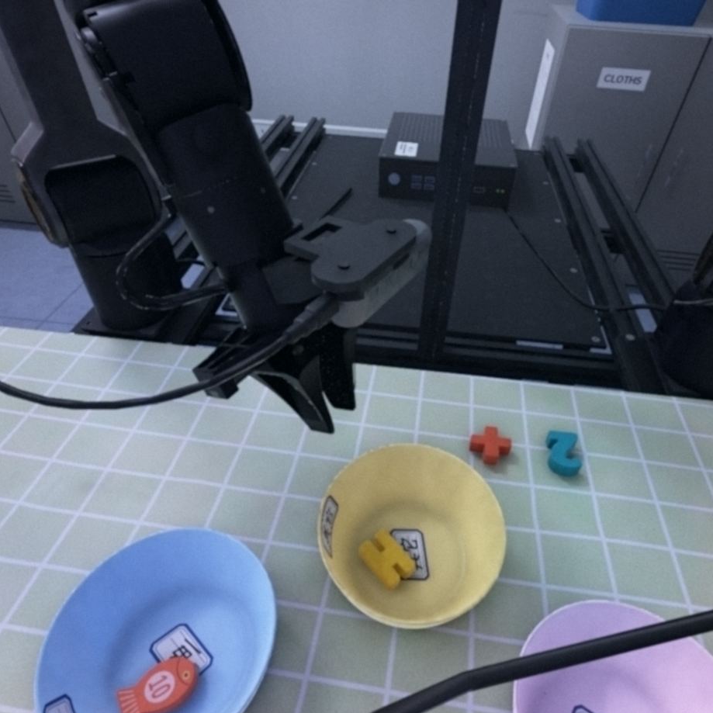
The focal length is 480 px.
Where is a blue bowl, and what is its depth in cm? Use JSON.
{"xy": [149, 582], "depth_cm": 29.5}
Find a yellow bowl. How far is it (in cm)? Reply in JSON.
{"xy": [395, 499], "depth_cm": 35.4}
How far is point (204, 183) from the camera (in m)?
0.235
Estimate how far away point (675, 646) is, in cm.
26.0
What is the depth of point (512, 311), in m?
0.613
